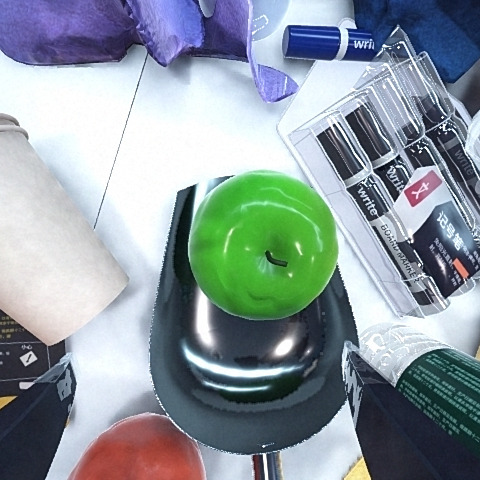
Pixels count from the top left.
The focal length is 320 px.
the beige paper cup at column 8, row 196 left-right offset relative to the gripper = left by 90 millimetres
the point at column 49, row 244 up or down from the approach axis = up
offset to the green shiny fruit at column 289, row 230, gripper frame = right by 34 millimetres, up by 23 millimetres and forward by 57 millimetres
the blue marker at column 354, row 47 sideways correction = right by 87 millimetres
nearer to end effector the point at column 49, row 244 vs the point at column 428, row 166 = the point at column 49, row 244
